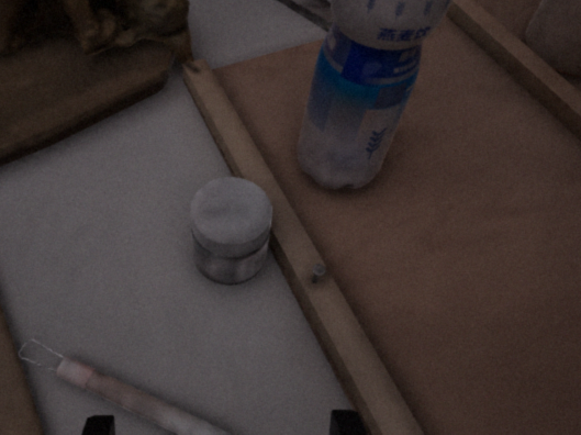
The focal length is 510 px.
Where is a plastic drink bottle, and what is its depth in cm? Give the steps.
Position in the image: (376, 52)
Endpoints: (317, 58), (415, 79)
Size in pixels = sqrt((415 - 317)^2 + (79 - 58)^2) = 100 px
Actual size ≈ 5.9 cm
Distance from the camera = focal length * actual size / size in pixels = 510 * 5.9 / 100 = 30.1 cm
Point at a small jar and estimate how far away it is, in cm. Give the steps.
Position in the image: (223, 270)
Endpoints: (192, 256), (265, 258)
Size in pixels = sqrt((265 - 192)^2 + (258 - 256)^2) = 73 px
Actual size ≈ 4.8 cm
Distance from the camera = focal length * actual size / size in pixels = 510 * 4.8 / 73 = 33.5 cm
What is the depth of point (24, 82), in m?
0.414
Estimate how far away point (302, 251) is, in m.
0.333
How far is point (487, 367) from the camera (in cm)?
30.6
